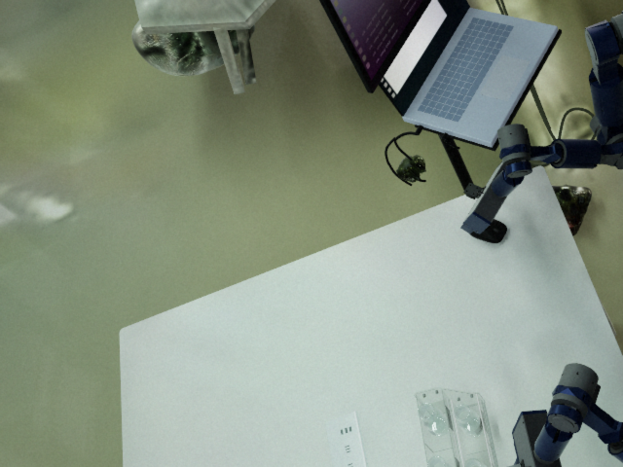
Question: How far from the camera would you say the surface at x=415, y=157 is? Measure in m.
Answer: 2.24m

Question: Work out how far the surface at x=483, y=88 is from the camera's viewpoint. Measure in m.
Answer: 2.10m

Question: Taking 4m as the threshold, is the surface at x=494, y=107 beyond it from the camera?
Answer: no

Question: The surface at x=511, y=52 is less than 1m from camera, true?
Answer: no

